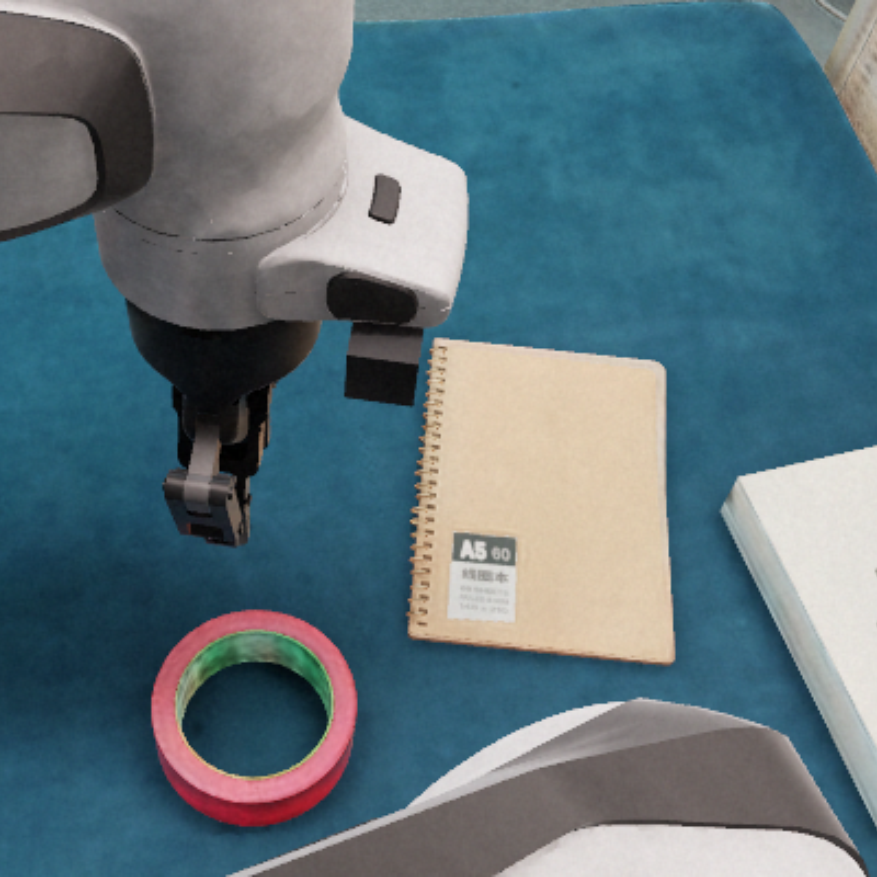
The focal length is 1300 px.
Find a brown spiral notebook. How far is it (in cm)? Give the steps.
Pixel: (533, 518)
Edges: (414, 487), (666, 513)
Size in pixels = sqrt((666 - 414)**2 + (513 - 487)**2) = 253 px
Physical size ~ 15.1 cm
Depth = focal length * physical size / size in pixels = 1300 * 15.1 / 253 = 77.6 cm
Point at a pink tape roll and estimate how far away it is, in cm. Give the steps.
Pixel: (176, 672)
Edges: (254, 609), (254, 826)
Size in pixels = 826 - 609 = 217 px
Physical size ~ 11.0 cm
Depth = focal length * physical size / size in pixels = 1300 * 11.0 / 217 = 65.9 cm
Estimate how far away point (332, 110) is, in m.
0.410
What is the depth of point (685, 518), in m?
0.780
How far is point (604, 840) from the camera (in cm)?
18.5
